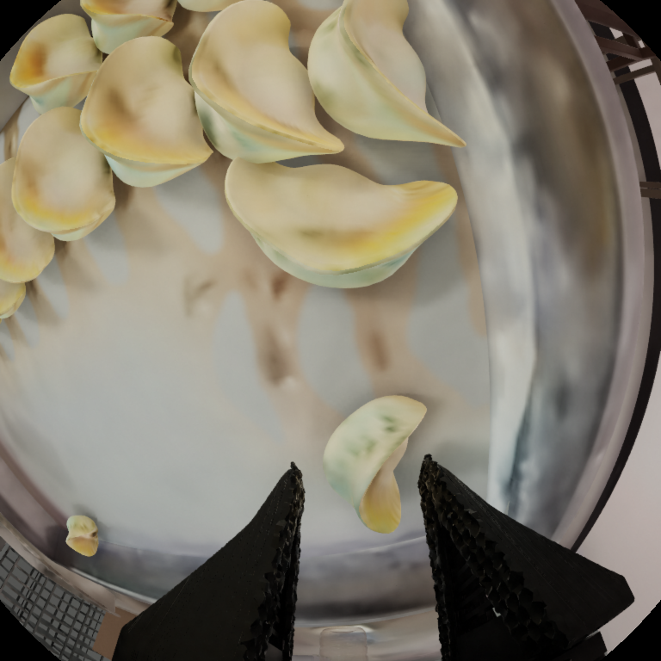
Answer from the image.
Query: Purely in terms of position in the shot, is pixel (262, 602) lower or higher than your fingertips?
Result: Lower.
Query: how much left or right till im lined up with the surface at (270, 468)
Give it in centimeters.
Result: Left 3.7 cm.
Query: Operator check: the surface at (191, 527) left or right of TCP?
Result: Left.
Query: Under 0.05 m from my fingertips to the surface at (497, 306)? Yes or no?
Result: No.
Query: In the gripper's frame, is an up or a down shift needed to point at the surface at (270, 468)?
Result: Down.
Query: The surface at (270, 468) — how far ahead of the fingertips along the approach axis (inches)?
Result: 0.7 in.
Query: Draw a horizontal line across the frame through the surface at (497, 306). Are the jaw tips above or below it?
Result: Below.
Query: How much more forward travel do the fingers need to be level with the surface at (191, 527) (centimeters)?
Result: 1.6 cm.
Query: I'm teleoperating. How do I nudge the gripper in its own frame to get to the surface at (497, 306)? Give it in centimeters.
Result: Right 4.1 cm / up 5.8 cm / forward 1.1 cm.
